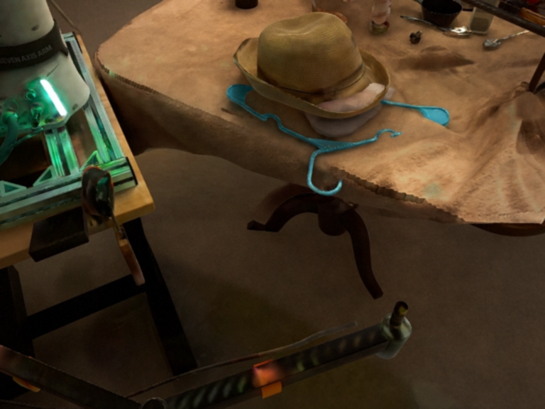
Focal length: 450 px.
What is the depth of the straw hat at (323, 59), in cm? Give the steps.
Physical size ≈ 18.1 cm
Edges: (279, 102), (351, 33)
Apparent size = √((351 - 279)² + (102 - 33)²) = 100 px
Distance from the camera = focal length · physical size / apparent size = 450 · 18.1 / 100 = 81.5 cm
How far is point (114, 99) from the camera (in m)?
0.978
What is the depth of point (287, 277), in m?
1.514
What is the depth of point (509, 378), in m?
1.291
